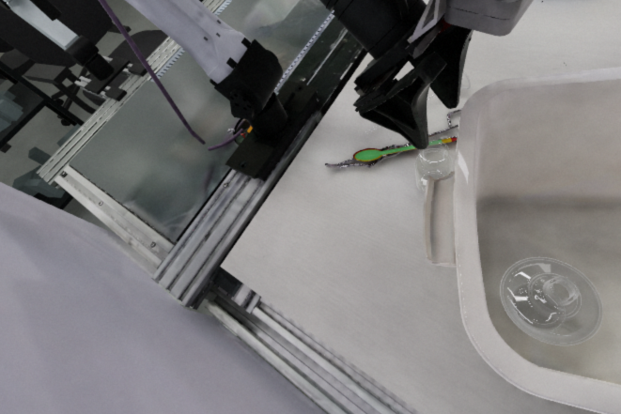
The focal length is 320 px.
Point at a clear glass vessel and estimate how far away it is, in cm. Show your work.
Location: (550, 309)
Opposite edges: (533, 337), (569, 264)
Size in pixels = sqrt((569 - 533)^2 + (337 - 264)^2) = 81 px
Real size ≈ 7.5 cm
Depth = focal length * real size / size in pixels = 320 * 7.5 / 81 = 29.6 cm
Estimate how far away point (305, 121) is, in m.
0.572
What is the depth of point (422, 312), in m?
0.364
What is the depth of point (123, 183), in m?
0.638
